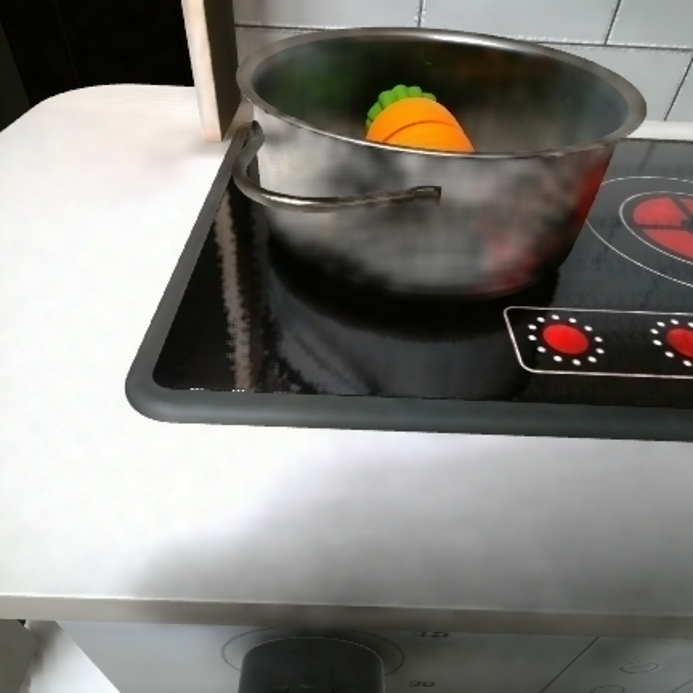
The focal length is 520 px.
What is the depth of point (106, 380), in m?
0.138
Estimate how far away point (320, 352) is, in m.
0.145
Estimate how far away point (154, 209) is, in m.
0.205
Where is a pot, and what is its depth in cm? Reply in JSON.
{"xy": [531, 141], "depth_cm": 20.6}
